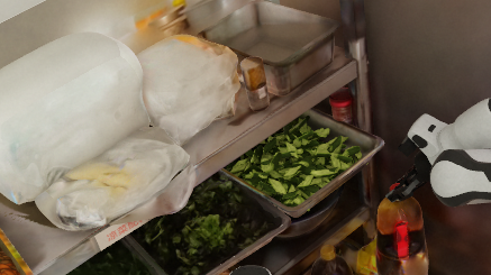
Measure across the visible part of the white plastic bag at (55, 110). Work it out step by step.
True size ~ 23.0 cm
Edges: (21, 57), (88, 160)
Size in pixels = sqrt((88 - 21)**2 + (160 - 57)**2) = 123 px
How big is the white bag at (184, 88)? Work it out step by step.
True size ~ 20.1 cm
Edges: (142, 95), (239, 80)
Size in pixels = sqrt((239 - 142)**2 + (95 - 80)**2) = 98 px
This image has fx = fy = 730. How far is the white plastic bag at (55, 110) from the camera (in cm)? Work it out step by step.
Depth = focal length * true size / size in pixels = 730 * 23.0 / 123 = 136.5 cm
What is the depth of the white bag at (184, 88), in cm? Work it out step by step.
Depth = focal length * true size / size in pixels = 730 * 20.1 / 98 = 149.7 cm
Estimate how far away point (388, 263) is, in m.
1.630
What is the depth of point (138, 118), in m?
1.449
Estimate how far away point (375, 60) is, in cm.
160.2
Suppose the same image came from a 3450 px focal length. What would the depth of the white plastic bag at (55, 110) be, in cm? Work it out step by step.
Depth = focal length * true size / size in pixels = 3450 * 23.0 / 123 = 645.1 cm
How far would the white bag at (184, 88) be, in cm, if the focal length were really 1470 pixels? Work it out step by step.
Depth = focal length * true size / size in pixels = 1470 * 20.1 / 98 = 301.5 cm
